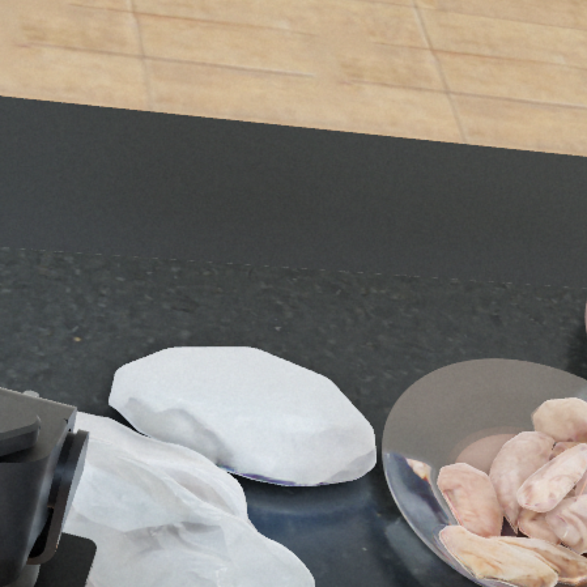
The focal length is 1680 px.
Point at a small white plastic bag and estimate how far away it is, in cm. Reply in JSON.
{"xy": [260, 422], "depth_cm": 110.4}
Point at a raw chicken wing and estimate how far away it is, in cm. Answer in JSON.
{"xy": [574, 526], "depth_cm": 113.1}
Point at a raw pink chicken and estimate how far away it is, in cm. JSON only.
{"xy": [477, 514], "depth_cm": 113.6}
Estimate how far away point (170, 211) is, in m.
1.301
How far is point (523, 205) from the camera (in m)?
1.451
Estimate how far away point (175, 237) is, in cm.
128.1
